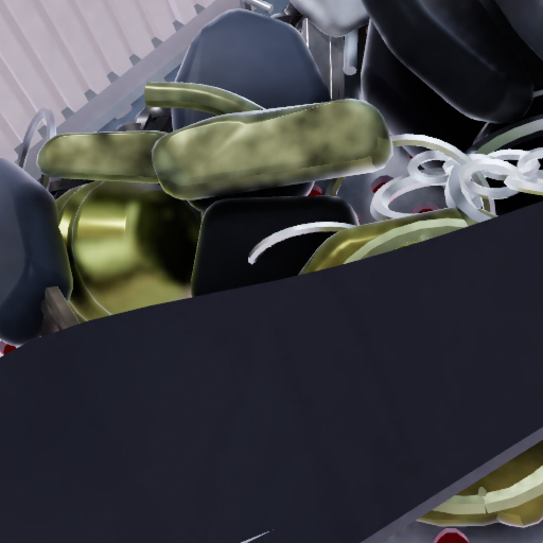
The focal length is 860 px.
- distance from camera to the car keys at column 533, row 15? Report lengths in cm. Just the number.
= 11.5
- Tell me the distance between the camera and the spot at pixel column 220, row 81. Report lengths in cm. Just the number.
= 13.9
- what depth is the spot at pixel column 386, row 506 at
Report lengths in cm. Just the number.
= 7.8
